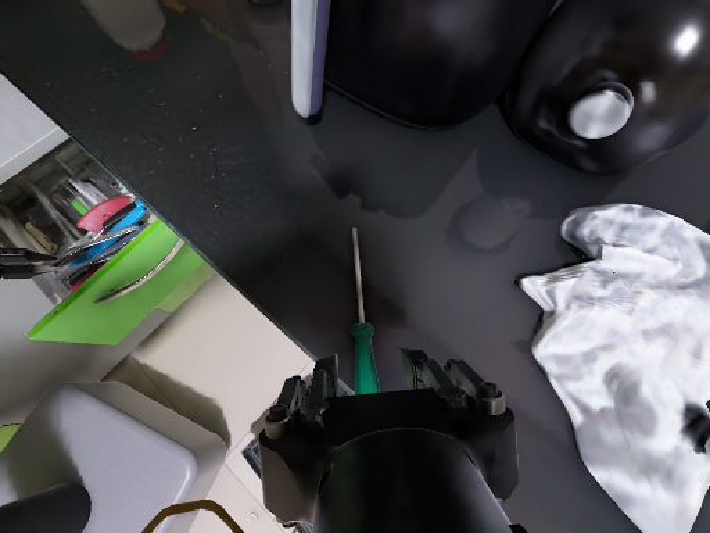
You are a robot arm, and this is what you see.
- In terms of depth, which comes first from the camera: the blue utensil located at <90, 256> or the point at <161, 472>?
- The blue utensil located at <90, 256> is the nearer one.
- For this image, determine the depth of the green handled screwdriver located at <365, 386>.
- The depth is 24.8 centimetres.
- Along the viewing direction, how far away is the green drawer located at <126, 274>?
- Its depth is about 50.9 centimetres.
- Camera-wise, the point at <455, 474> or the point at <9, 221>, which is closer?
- Pretty sure it's the point at <455, 474>.
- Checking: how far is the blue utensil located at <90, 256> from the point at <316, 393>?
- Around 65.0 centimetres, point to point.
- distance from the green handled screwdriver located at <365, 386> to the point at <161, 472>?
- My estimate is 80.1 centimetres.
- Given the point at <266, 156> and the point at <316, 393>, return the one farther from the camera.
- My answer is the point at <266, 156>.
